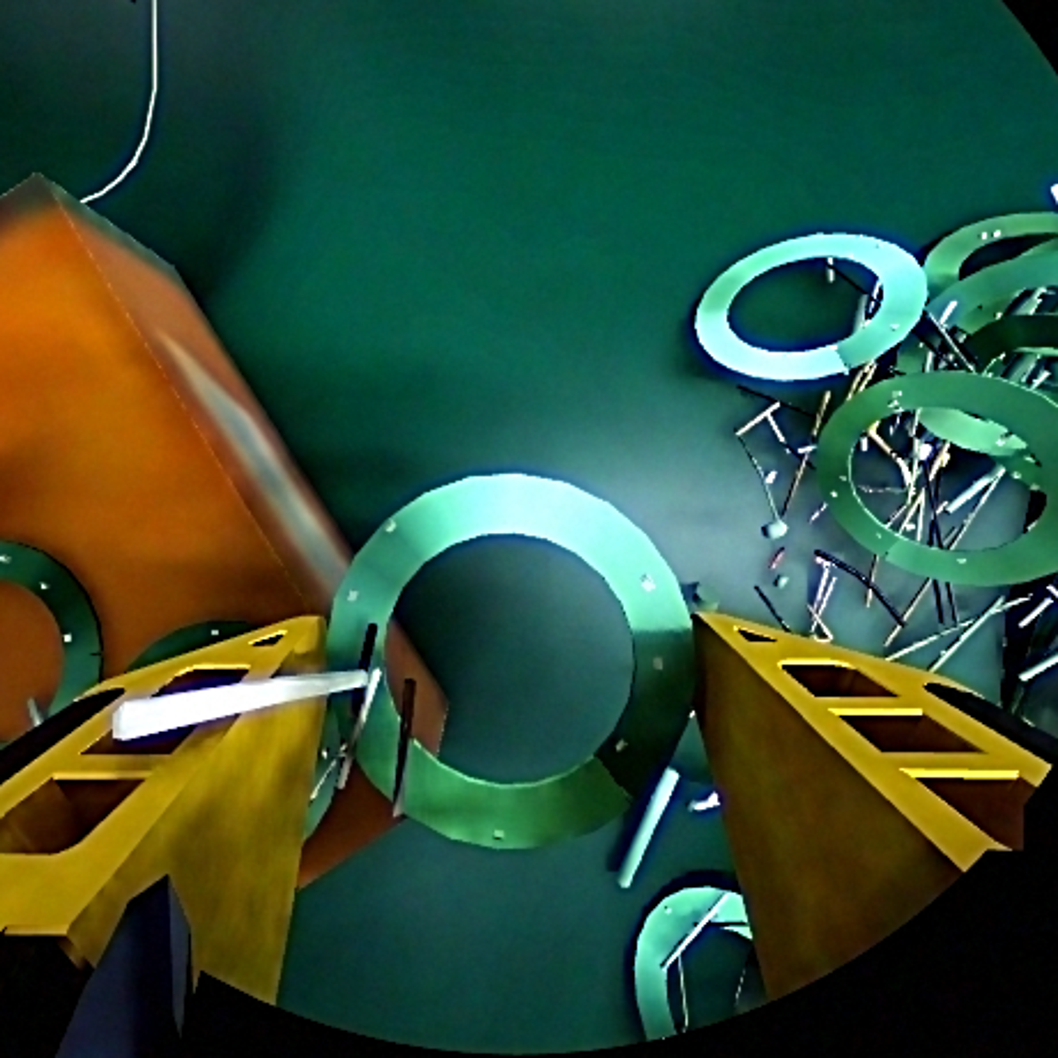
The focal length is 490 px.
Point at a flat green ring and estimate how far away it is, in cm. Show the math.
Pixel: (594, 792)
Edge pixels: (379, 789), (472, 478)
Apparent size = √((472 − 379)² + (789 − 478)²) = 325 px
True size ≈ 5.9 cm
Depth = focal length × true size ÷ apparent size = 490 × 5.9 ÷ 325 = 8.9 cm
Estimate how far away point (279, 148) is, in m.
0.214
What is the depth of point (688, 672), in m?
0.087
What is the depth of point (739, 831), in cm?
7.7
